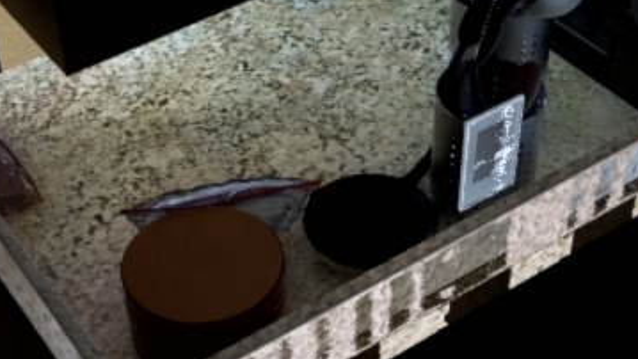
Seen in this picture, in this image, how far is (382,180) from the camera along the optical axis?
4.573 feet

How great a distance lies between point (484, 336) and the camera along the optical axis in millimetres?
1399

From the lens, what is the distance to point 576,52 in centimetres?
160.1

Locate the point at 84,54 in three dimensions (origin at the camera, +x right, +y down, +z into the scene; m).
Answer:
(-0.160, -0.085, 0.826)

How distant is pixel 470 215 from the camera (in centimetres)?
133.1

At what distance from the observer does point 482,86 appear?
134.9 centimetres

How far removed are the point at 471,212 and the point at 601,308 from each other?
1.019 ft

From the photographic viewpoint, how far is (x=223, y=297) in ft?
3.862

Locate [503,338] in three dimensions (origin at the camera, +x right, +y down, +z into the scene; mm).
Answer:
(215, 185, 1430)

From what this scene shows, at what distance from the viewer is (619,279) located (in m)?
1.524

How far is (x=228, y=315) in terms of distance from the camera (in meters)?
1.161
